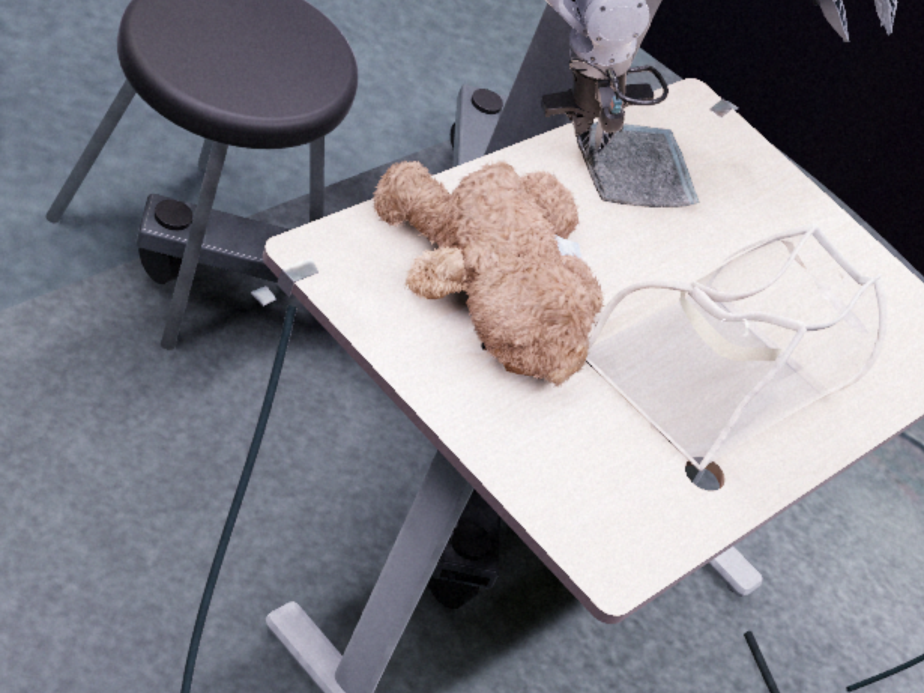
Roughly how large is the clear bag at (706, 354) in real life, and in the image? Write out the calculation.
Actual size: about 32.2 cm
Opposite edges: (626, 401), (855, 269)
Apparent size = sqrt((855 - 626)^2 + (401 - 269)^2) = 264 px
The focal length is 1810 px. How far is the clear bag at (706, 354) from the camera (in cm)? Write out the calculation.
Depth = focal length * actual size / apparent size = 1810 * 32.2 / 264 = 220.8 cm
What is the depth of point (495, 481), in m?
1.932
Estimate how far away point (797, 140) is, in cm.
357.5
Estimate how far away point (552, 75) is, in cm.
245.4
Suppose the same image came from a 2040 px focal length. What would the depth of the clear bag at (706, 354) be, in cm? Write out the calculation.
Depth = focal length * actual size / apparent size = 2040 * 32.2 / 264 = 248.8 cm
